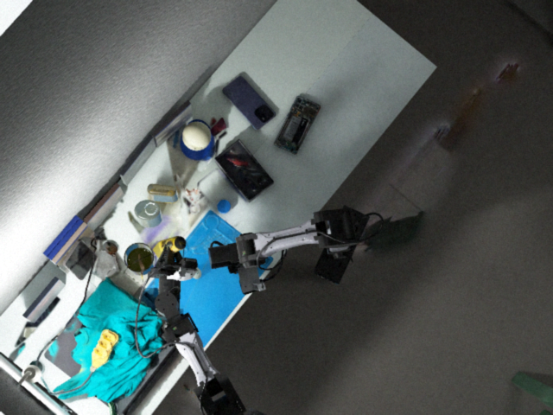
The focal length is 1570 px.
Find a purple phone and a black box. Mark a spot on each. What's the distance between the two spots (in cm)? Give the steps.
Purple phone: at (256, 109), depth ≈ 442.1 cm
Black box: at (246, 186), depth ≈ 438.4 cm
Gap in the image plane ≈ 21.9 cm
Depth gap = 442.1 - 438.4 = 3.7 cm
Straight-line distance = sqrt(gap in the image plane^2 + depth gap^2) = sqrt(21.9^2 + 3.7^2) = 22.2 cm
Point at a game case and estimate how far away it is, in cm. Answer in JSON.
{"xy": [100, 214], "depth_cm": 428.5}
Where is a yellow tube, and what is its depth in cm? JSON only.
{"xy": [174, 244], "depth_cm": 407.1}
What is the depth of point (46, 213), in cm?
386.9
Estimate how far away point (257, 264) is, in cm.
401.0
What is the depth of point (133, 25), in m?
3.259
